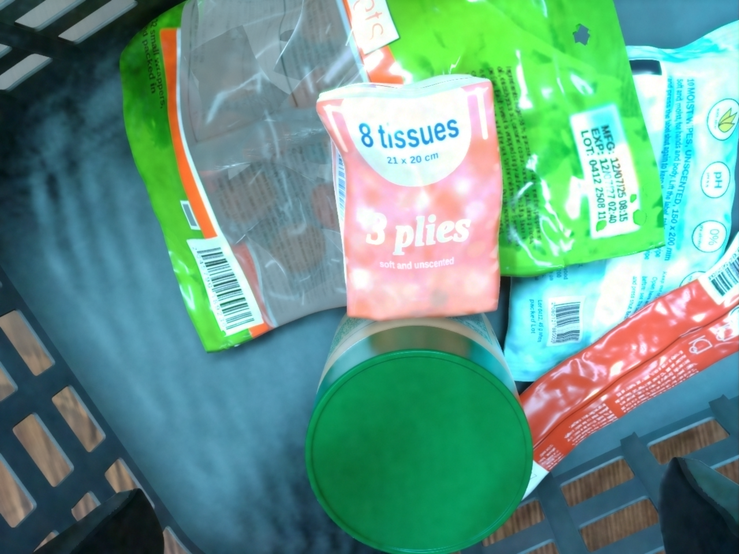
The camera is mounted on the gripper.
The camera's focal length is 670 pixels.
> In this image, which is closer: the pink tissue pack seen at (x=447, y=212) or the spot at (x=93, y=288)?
pink tissue pack seen at (x=447, y=212)
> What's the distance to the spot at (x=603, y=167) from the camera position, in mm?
205
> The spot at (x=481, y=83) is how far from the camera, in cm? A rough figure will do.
18
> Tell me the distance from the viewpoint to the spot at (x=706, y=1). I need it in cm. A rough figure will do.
24
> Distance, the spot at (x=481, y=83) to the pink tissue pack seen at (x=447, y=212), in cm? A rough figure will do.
4
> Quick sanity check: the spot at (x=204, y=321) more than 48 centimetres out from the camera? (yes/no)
No.
